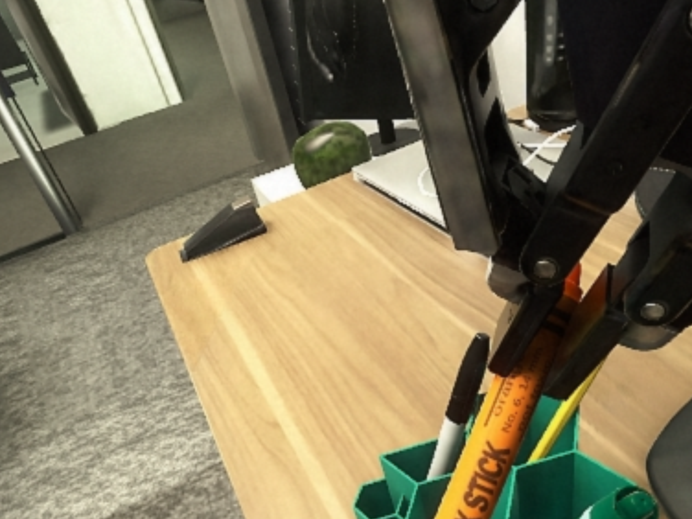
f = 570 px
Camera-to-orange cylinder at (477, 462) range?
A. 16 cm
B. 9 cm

A

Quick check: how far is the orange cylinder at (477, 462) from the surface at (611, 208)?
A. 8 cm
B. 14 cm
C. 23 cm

A

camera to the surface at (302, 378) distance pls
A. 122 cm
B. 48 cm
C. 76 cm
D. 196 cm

B

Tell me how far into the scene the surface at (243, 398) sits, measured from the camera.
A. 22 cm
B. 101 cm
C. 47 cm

C

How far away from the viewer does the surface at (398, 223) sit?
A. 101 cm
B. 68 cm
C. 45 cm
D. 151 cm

B

